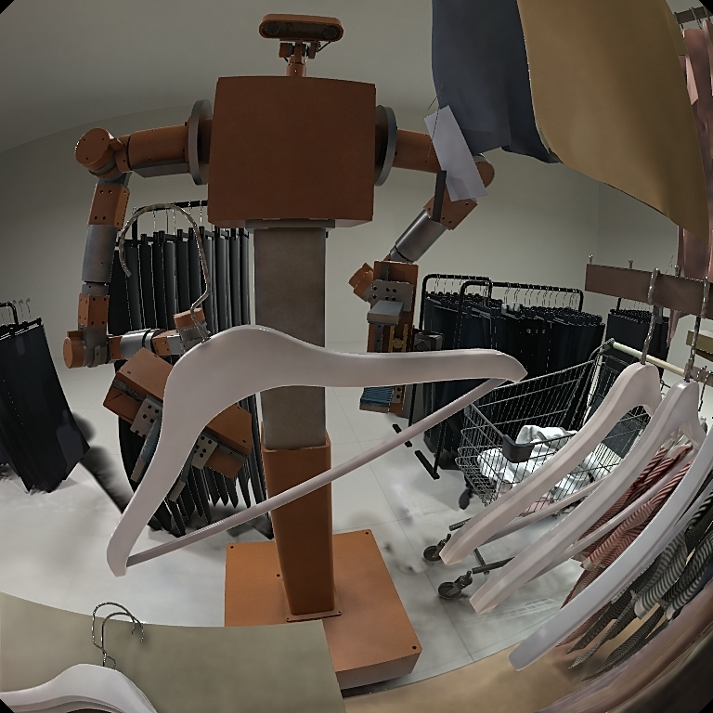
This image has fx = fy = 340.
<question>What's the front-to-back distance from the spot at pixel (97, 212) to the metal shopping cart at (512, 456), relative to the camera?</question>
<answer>343 millimeters</answer>
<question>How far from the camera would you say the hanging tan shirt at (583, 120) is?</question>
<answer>222 millimeters</answer>
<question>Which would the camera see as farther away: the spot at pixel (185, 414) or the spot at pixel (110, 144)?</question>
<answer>The spot at pixel (110, 144)</answer>
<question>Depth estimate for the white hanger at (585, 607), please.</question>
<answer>137 millimeters</answer>
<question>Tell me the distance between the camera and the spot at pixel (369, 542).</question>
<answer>1146 millimeters</answer>
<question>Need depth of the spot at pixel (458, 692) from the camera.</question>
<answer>638 millimeters</answer>
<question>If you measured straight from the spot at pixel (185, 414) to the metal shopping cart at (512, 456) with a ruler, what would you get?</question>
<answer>854 millimeters</answer>
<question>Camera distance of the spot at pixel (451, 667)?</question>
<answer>796 millimeters</answer>
